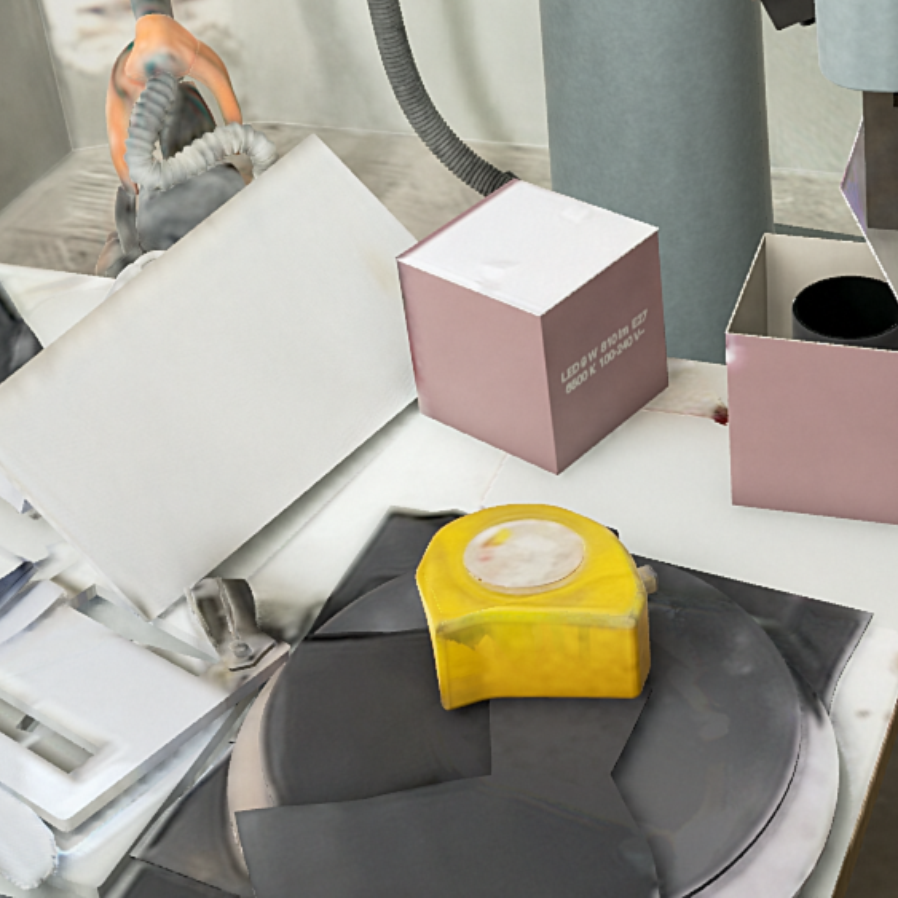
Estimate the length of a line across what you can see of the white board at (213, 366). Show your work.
True size: about 12.7 cm
Opposite edges: (136, 274), (313, 484)
Apparent size = sqrt((313 - 136)^2 + (484 - 274)^2) = 275 px
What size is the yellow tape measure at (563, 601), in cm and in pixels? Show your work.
True size: about 8.7 cm
Opposite edges: (424, 610), (647, 596)
Apparent size = sqrt((647 - 424)^2 + (610 - 596)^2) = 223 px
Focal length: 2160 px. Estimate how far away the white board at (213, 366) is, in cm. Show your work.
Depth = focal length * true size / apparent size = 2160 * 12.7 / 275 = 99.8 cm
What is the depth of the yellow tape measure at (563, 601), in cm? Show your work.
Depth = focal length * true size / apparent size = 2160 * 8.7 / 223 = 84.3 cm
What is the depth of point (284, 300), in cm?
103.3
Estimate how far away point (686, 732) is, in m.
0.831
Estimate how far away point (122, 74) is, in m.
2.505
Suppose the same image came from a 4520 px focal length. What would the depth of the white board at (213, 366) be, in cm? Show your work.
Depth = focal length * true size / apparent size = 4520 * 12.7 / 275 = 208.7 cm
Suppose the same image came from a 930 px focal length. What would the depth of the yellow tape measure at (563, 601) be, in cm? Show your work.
Depth = focal length * true size / apparent size = 930 * 8.7 / 223 = 36.3 cm
